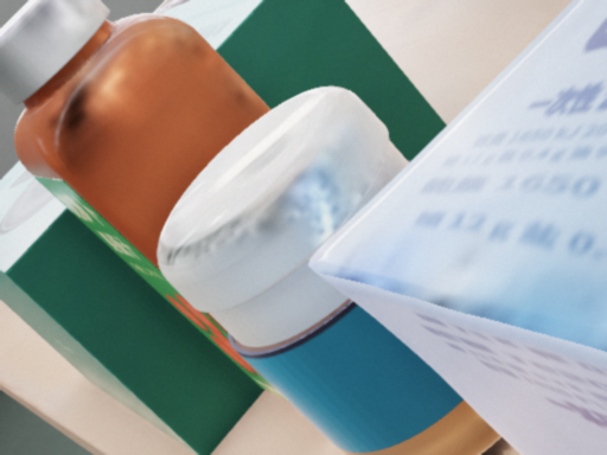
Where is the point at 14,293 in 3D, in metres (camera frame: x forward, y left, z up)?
(0.391, 0.100, -0.023)

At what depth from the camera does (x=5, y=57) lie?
302 millimetres

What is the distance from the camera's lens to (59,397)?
53.5 cm

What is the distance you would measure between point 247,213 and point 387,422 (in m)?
0.063

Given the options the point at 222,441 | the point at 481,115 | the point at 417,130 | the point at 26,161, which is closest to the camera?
the point at 481,115

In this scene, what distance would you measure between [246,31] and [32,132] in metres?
0.100

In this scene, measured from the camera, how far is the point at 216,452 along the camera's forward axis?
38.1 centimetres

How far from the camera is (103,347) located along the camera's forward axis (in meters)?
0.363

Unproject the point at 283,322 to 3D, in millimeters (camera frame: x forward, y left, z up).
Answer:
(259, 4, -22)

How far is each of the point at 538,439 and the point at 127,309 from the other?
0.197m

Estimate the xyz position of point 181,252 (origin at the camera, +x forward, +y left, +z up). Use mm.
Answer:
(260, 28, -6)

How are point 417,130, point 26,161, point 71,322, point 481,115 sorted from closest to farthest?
point 481,115, point 26,161, point 71,322, point 417,130

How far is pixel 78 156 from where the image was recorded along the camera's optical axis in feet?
0.975

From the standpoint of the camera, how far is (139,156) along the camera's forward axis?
304 millimetres

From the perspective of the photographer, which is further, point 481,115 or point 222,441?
point 222,441

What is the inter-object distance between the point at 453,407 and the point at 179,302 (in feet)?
0.352

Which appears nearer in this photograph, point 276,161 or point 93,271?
point 276,161

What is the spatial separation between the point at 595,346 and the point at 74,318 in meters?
0.256

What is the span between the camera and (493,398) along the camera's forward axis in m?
0.195

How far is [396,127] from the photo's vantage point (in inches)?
15.94

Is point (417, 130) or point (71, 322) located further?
point (417, 130)

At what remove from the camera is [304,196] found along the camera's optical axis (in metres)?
0.246

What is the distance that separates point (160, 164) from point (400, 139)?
0.125m
